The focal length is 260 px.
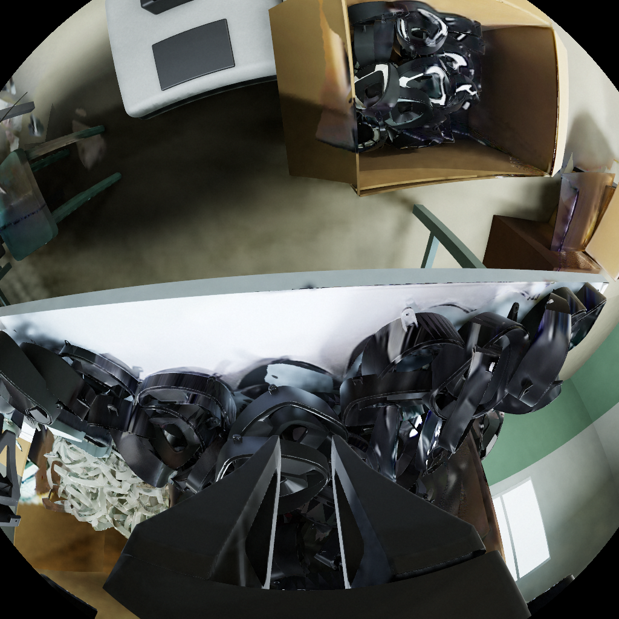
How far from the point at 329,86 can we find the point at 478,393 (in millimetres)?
521

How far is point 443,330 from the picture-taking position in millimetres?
223

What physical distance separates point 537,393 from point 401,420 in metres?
0.19

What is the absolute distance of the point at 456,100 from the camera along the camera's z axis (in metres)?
0.48

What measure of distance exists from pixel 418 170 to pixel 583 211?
3.209 feet

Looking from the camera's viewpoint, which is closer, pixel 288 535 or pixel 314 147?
pixel 288 535

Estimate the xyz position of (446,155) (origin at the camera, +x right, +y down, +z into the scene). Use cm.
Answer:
(39.1, -44.0, 58.3)

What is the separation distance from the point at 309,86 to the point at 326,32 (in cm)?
12.2

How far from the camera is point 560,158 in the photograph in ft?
1.37

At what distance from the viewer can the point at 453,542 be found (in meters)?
0.03

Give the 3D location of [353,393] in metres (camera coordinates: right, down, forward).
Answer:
(0.043, 0.083, 0.244)

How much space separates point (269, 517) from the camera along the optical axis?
0.238 feet

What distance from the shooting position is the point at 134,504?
377mm

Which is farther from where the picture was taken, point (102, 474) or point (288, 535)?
point (102, 474)

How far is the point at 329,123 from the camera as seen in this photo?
41.0 cm

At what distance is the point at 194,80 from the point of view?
423 millimetres

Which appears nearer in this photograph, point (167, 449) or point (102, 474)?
point (167, 449)
